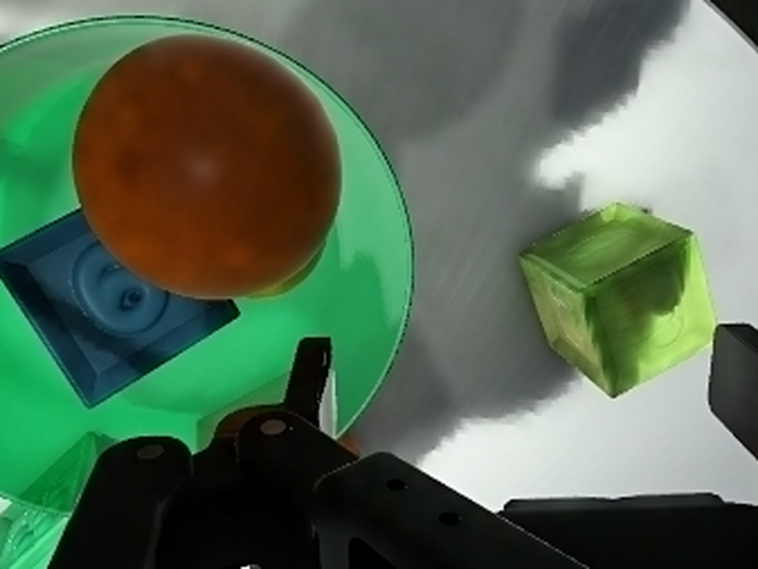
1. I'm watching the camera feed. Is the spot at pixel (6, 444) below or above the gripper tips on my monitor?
In the photo, the spot at pixel (6, 444) is below the gripper tips.
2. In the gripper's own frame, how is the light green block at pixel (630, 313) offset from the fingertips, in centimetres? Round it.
It's 7 cm to the right, 3 cm down and 11 cm forward.
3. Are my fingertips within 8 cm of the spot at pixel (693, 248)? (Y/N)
N
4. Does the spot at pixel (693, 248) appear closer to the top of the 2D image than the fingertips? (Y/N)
Y.
